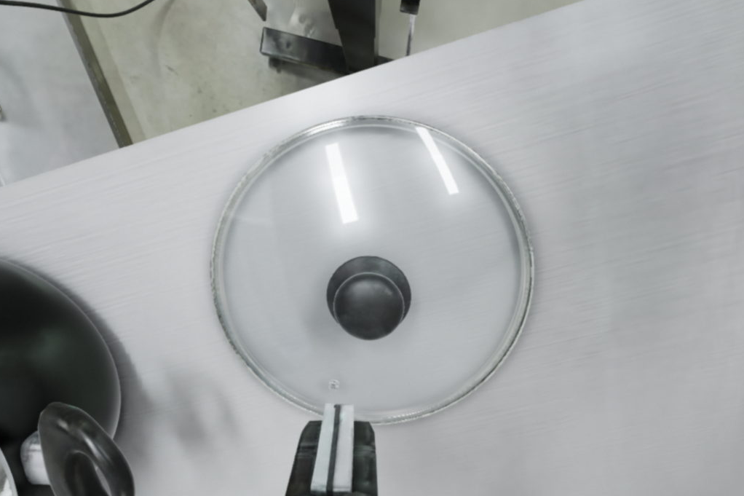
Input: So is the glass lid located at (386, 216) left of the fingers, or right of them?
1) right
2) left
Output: 1
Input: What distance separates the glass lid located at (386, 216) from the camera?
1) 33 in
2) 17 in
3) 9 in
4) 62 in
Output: 3
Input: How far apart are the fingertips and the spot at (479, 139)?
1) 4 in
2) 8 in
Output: 2
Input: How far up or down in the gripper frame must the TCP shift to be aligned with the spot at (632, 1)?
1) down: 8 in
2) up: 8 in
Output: 2
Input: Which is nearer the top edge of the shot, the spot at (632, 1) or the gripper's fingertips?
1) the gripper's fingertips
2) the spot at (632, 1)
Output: 2
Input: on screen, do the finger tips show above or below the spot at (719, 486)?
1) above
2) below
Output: 1
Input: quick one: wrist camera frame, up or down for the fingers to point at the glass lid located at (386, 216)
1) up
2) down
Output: 1
